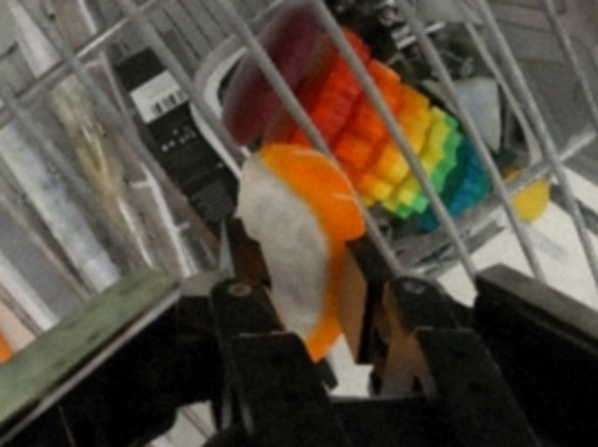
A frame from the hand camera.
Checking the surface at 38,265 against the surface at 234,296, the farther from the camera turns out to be the surface at 38,265.
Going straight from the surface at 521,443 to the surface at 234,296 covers 2.4 inches.
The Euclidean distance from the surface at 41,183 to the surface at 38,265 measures 4.2 inches.
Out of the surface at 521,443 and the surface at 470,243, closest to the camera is the surface at 521,443.
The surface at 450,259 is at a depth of 28.7 inches.
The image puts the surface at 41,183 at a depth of 27.3 inches.
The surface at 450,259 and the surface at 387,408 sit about 25.6 inches from each other.
